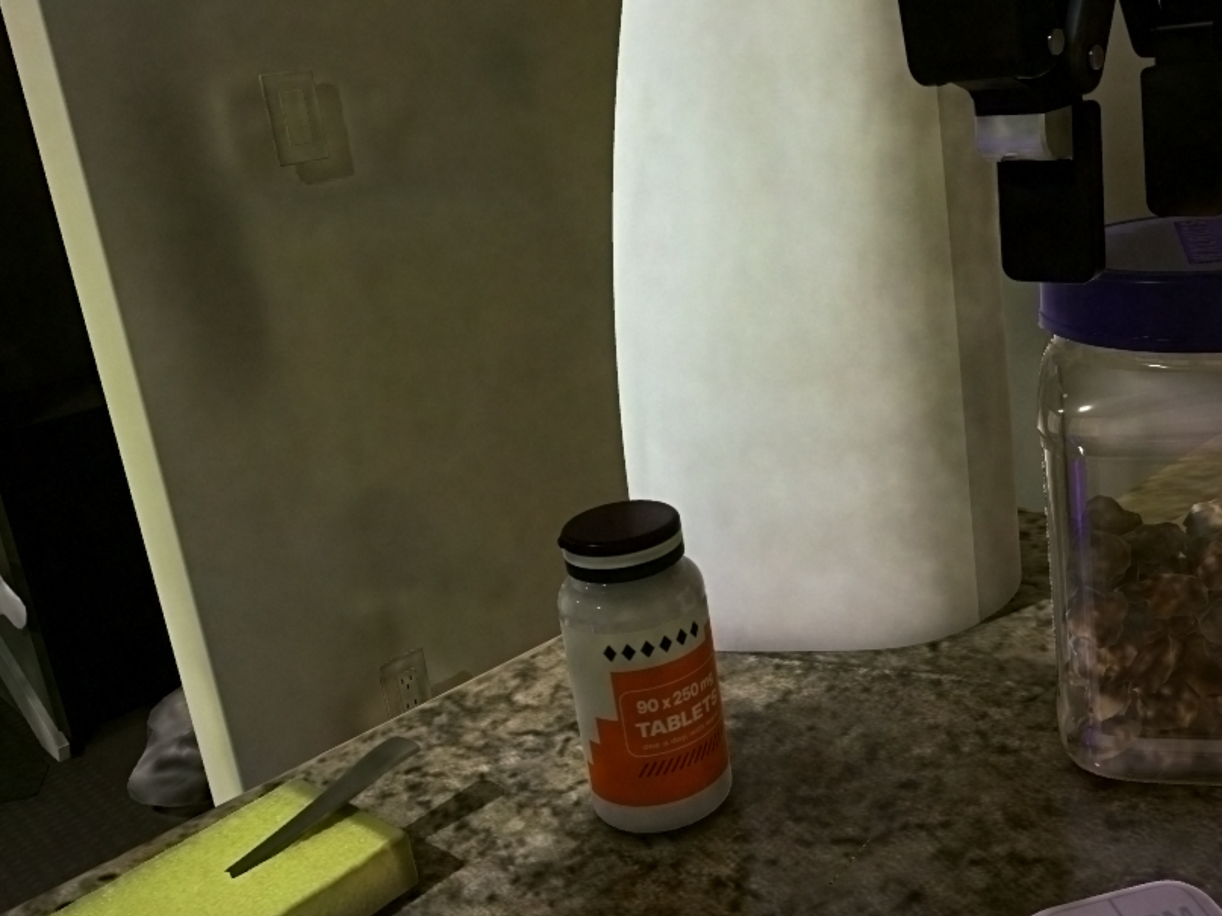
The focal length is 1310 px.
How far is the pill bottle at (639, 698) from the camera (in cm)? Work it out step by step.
Physical size ≈ 4.9 cm
Edge pixels: (575, 710), (719, 684)
Size in the image = sqrt((719 - 575)^2 + (710 - 684)^2) = 146 px
Depth = focal length * physical size / size in the image = 1310 * 4.9 / 146 = 44.0 cm
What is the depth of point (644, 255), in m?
0.53
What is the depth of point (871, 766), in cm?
46.9
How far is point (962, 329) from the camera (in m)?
0.53
